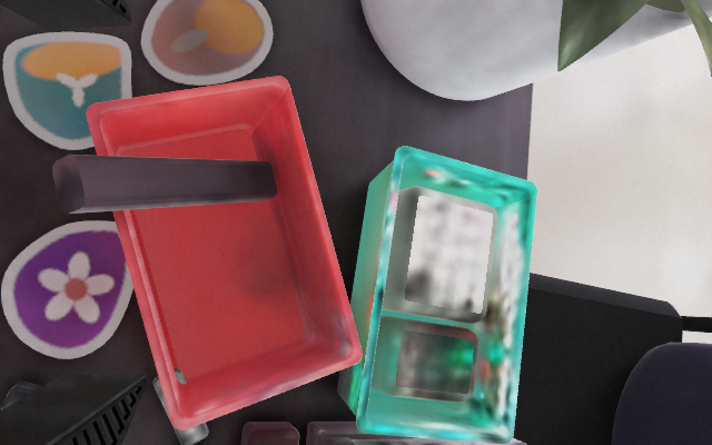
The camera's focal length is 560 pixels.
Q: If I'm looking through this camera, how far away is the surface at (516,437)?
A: 65.6 centimetres
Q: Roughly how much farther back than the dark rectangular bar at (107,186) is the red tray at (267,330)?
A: 9.6 centimetres
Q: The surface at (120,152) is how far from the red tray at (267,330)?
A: 12.2 centimetres
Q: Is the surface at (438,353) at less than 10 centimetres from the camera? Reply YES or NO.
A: NO
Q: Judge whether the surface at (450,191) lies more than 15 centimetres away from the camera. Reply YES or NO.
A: YES
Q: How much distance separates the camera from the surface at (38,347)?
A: 26.8 centimetres
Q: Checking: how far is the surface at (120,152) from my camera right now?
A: 28.9 centimetres
